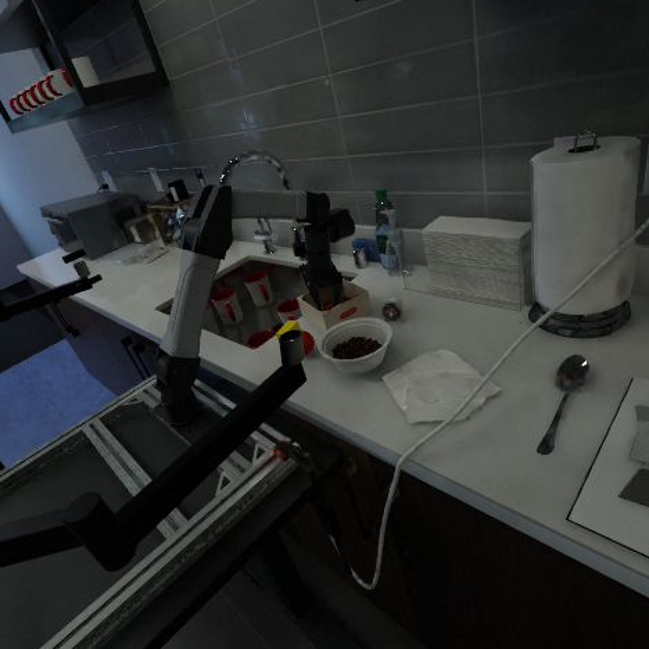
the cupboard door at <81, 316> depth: 199.1 cm
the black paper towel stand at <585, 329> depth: 80.6 cm
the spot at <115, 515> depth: 38.8 cm
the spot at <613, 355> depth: 76.1 cm
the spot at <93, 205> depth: 210.7 cm
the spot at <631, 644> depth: 56.5 cm
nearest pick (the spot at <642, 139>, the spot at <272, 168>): The spot at <642, 139>
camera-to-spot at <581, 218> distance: 72.0 cm
